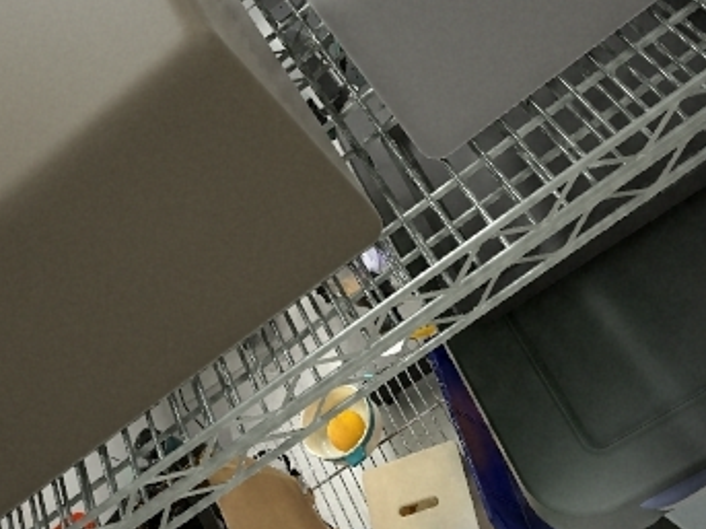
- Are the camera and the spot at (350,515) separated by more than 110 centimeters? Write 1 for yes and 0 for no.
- 1
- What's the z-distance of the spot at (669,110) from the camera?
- about 48.5 centimeters
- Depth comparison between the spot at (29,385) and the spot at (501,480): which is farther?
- the spot at (501,480)
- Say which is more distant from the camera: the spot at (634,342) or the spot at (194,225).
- the spot at (634,342)
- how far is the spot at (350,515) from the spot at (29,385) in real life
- about 182.4 centimeters
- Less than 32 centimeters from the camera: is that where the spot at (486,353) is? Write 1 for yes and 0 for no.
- 0
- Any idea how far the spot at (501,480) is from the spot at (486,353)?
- about 56.8 centimeters
